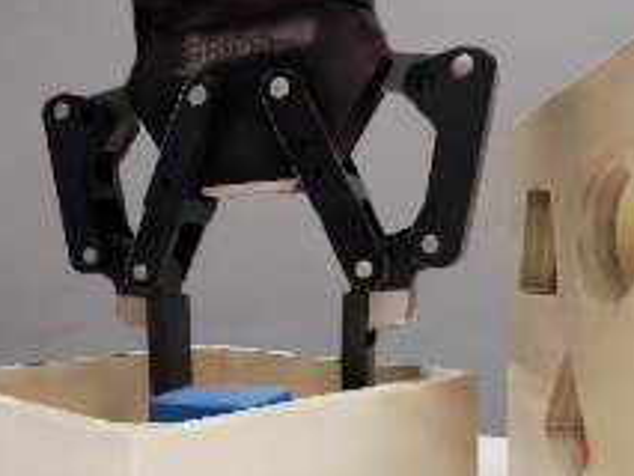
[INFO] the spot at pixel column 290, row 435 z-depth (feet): 0.6
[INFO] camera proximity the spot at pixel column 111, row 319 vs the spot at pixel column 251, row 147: spot at pixel column 251, row 147
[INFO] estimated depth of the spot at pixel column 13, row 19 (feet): 6.3
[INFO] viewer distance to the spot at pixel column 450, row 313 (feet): 5.0
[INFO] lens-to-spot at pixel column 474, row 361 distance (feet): 4.9
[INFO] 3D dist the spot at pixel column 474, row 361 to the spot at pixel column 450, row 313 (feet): 0.3
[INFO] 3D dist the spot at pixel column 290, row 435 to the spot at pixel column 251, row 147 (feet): 0.3
